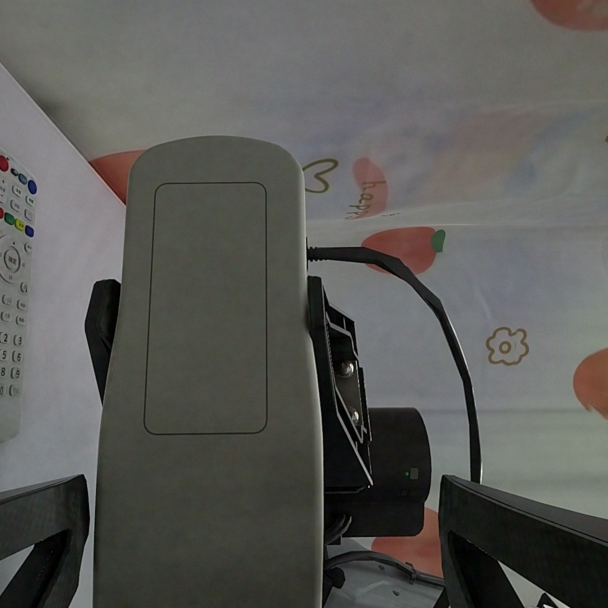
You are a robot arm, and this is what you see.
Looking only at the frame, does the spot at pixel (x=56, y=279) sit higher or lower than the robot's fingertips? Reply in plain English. In the frame, the spot at pixel (x=56, y=279) appears higher than the robot's fingertips.
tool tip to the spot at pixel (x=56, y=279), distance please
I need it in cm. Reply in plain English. The separation between the fingertips and the spot at pixel (x=56, y=279) measures 32.8 centimetres.
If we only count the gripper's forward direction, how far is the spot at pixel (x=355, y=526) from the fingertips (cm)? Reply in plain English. Projected onto the approach axis, the distance from the fingertips to the spot at pixel (x=355, y=526) comes to 13.7 centimetres.
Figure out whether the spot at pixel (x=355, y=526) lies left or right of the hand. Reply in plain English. From the hand's current position, the spot at pixel (x=355, y=526) is to the right.
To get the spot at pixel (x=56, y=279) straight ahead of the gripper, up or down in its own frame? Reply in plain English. In the tool frame, pointing straight at the spot at pixel (x=56, y=279) requires the gripper to move up.
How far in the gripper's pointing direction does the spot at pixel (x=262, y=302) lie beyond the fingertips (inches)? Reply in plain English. The approach-axis offset between the TCP and the spot at pixel (x=262, y=302) is 0.5 inches.
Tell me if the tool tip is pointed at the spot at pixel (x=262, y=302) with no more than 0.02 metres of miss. No.
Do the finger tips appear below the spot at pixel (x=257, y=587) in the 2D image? No.
